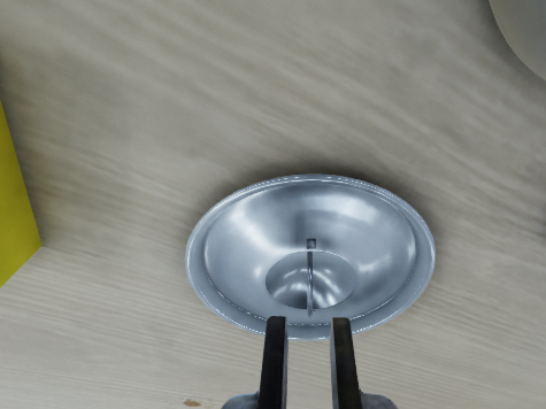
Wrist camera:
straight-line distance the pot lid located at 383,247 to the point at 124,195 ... 0.117 m
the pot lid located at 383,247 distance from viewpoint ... 0.132 m
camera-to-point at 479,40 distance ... 0.090 m
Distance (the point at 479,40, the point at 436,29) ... 0.015 m
